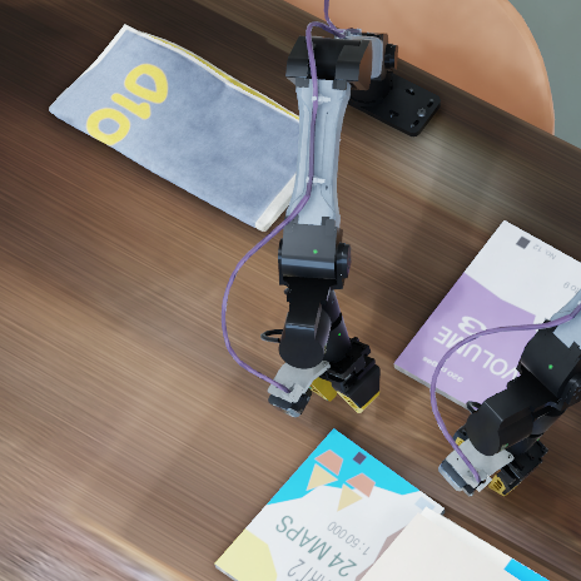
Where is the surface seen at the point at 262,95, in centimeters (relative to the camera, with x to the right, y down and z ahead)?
(-3.9, -26.9, 407.9)

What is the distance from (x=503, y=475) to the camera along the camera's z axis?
3.65 m

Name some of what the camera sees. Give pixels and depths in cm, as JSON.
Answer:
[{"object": "grey-blue towel", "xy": [124, 93], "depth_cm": 409.3}]

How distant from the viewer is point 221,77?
4091mm

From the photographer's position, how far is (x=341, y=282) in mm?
3635

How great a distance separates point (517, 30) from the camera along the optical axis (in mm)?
4066

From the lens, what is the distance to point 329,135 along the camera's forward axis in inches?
142.31

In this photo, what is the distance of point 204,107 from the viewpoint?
4.07m

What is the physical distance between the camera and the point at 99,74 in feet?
13.50

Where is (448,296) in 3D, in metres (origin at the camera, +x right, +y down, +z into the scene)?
(0.209, 0.007, 3.882)

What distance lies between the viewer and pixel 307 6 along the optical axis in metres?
4.24
